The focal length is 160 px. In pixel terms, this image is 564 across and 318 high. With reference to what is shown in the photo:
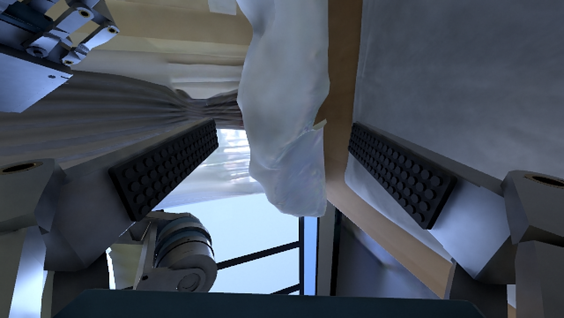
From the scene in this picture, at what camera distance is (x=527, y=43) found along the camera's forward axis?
112 mm

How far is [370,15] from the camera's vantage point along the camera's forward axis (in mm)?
224

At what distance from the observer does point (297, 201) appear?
0.602ft

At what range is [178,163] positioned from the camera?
7.5 centimetres

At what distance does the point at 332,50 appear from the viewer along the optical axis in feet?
1.070

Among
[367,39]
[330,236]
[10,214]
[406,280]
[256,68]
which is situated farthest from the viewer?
[330,236]

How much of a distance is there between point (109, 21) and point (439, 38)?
0.299 metres

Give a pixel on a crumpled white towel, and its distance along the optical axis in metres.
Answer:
(278, 124), 0.095 metres

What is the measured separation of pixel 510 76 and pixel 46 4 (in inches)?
14.29

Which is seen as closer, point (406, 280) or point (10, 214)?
point (10, 214)

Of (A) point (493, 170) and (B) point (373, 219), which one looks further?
(B) point (373, 219)

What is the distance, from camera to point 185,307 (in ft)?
0.058

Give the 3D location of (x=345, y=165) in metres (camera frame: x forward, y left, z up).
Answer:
(0.330, -0.127, -0.013)

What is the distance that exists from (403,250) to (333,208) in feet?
4.829

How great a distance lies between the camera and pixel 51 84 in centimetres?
16.0

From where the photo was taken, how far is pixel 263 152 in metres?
0.111

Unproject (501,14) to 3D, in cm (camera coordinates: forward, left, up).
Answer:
(12.1, -16.2, 10.6)
